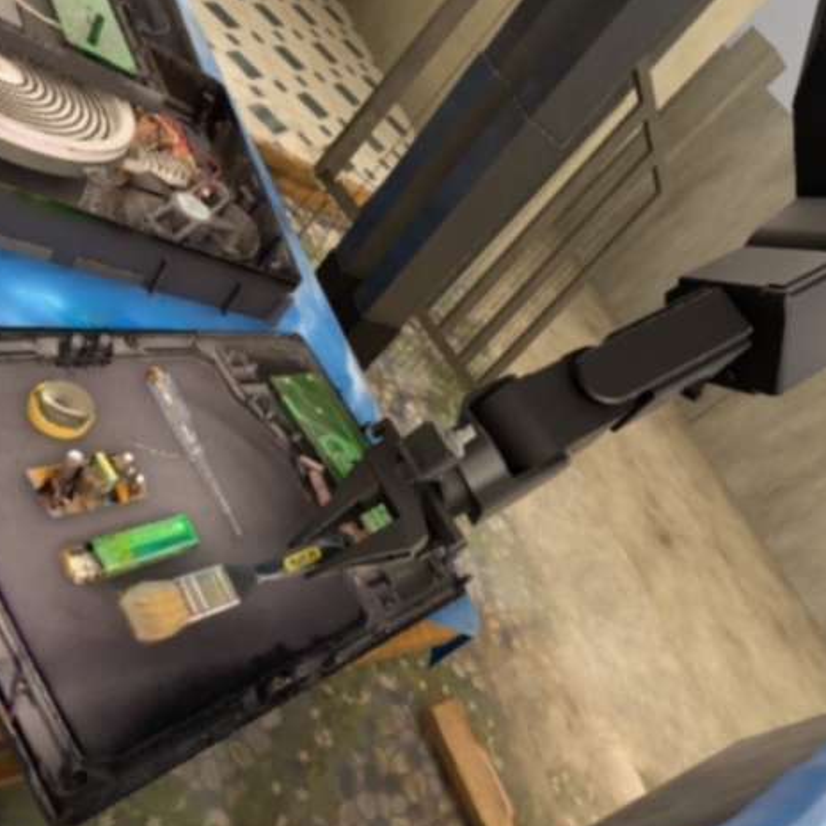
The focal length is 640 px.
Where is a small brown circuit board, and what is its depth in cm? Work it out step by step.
Location: (68, 480)
Opposite edges: (79, 453), (92, 509)
Size in pixels = √((92 - 79)² + (509 - 453)²) = 57 px
Actual size ≈ 3.6 cm
Depth = focal length · actual size / size in pixels = 640 · 3.6 / 57 = 40.4 cm
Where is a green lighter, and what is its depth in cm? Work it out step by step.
Location: (118, 556)
Opposite edges: (65, 568), (195, 532)
Size in pixels = √((195 - 65)² + (568 - 532)²) = 135 px
Actual size ≈ 8.4 cm
Depth = focal length · actual size / size in pixels = 640 · 8.4 / 135 = 39.8 cm
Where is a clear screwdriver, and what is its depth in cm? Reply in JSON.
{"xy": [178, 423], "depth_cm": 47.6}
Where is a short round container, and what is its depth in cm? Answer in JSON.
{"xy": [54, 397], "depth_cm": 40.9}
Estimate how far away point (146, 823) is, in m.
0.96
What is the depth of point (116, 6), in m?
0.63
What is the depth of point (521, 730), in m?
1.58
